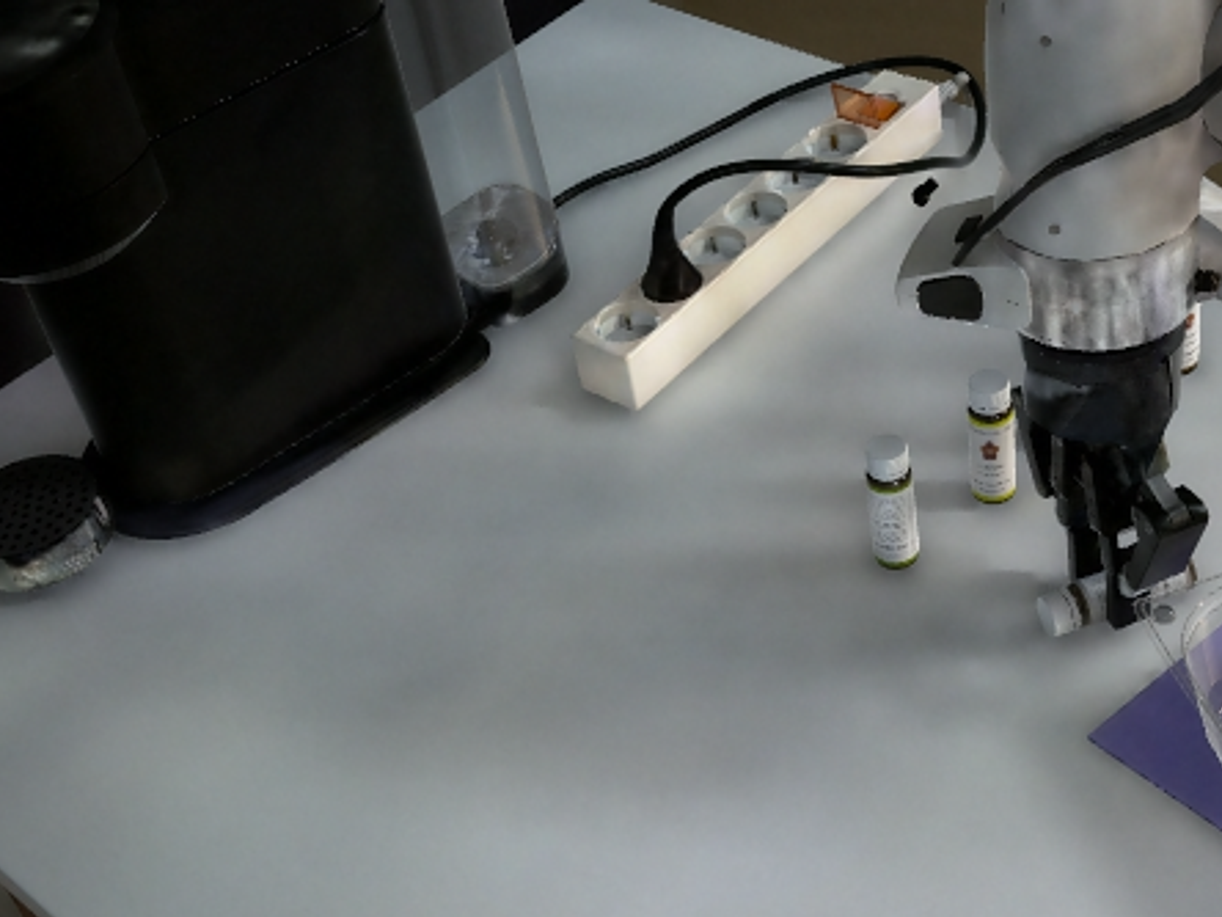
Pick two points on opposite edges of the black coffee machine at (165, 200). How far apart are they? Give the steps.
Physical size ≈ 24.2 cm
Endpoints: (27, 292), (396, 47)
Size in the image = √((396 - 27)² + (292 - 47)²) = 443 px
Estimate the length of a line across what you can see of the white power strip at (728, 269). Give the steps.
Physical size ≈ 6.0 cm
Endpoints: (693, 230), (758, 302)
Size in the image = √((758 - 693)² + (302 - 230)²) = 97 px
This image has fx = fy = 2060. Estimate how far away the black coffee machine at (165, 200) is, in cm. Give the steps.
Depth = focal length · physical size / size in the image = 2060 · 24.2 / 443 = 112.5 cm
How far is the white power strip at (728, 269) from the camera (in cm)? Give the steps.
Depth = focal length · physical size / size in the image = 2060 · 6.0 / 97 = 127.4 cm
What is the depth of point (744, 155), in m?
1.40
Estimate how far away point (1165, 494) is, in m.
0.94
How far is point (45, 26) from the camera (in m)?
1.01
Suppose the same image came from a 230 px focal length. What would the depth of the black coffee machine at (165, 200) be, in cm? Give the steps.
Depth = focal length · physical size / size in the image = 230 · 24.2 / 443 = 12.6 cm
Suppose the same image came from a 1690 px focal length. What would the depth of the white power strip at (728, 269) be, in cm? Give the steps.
Depth = focal length · physical size / size in the image = 1690 · 6.0 / 97 = 104.5 cm
